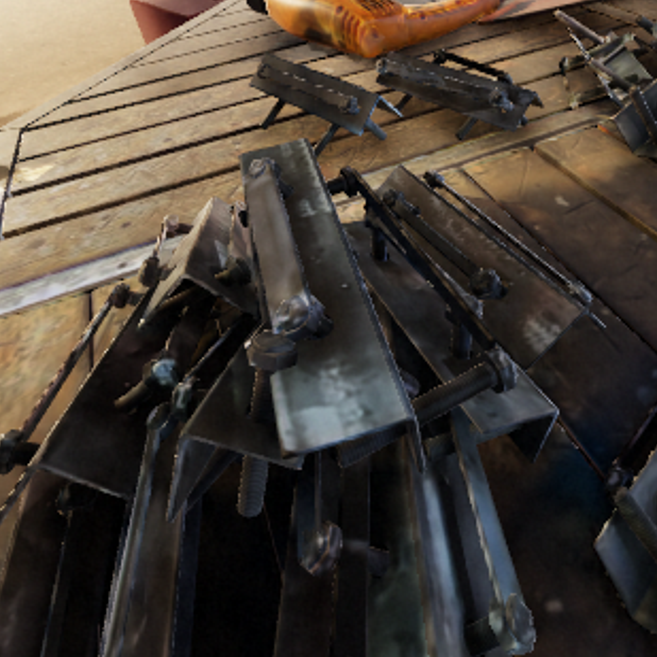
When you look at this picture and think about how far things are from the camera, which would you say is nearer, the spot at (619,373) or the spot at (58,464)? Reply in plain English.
the spot at (58,464)
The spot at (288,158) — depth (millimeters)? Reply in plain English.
About 217 mm from the camera.
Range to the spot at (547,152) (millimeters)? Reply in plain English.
The camera is 361 mm from the spot at (547,152).
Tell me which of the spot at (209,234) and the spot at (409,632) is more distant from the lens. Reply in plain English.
The more distant is the spot at (209,234).
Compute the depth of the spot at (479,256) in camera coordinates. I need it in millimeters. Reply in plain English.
Approximately 241 mm.
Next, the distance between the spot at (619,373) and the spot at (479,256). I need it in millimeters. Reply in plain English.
Around 88 mm, point to point.
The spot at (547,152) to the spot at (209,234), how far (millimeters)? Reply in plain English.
roughly 263 mm
